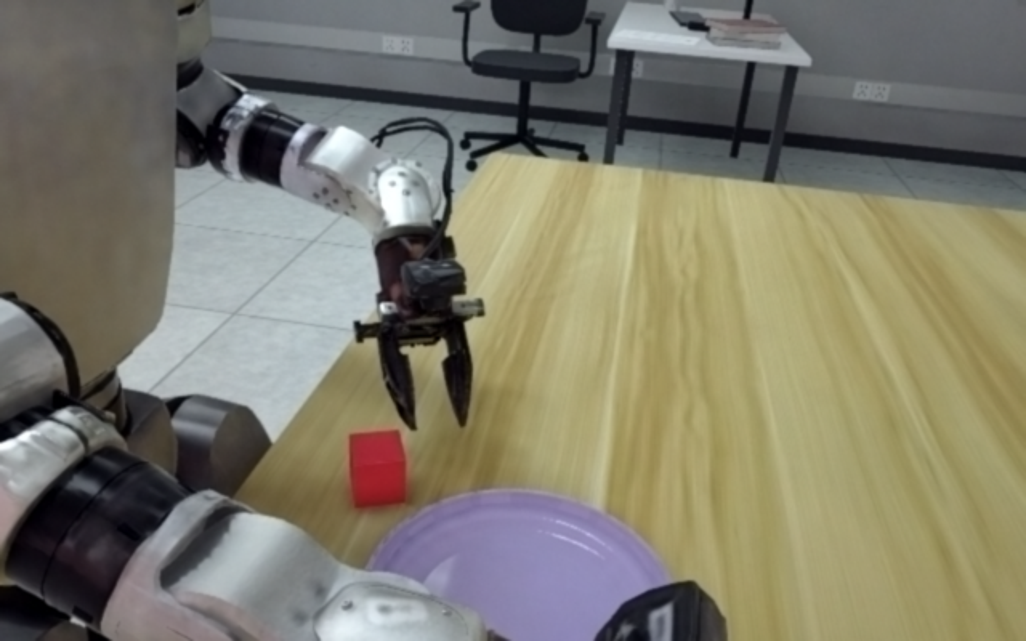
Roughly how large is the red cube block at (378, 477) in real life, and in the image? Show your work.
Physical size ≈ 5.4 cm
Edges: (374, 431), (381, 504)
Size in pixels = sqrt((381 - 374)^2 + (504 - 431)^2) = 73 px
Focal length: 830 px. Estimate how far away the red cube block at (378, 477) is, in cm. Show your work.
Depth = focal length * physical size / size in pixels = 830 * 5.4 / 73 = 61.4 cm
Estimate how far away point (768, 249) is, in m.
1.14
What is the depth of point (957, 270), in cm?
111.3
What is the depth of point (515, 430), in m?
0.71
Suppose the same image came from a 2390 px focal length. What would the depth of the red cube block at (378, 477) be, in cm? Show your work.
Depth = focal length * physical size / size in pixels = 2390 * 5.4 / 73 = 176.8 cm
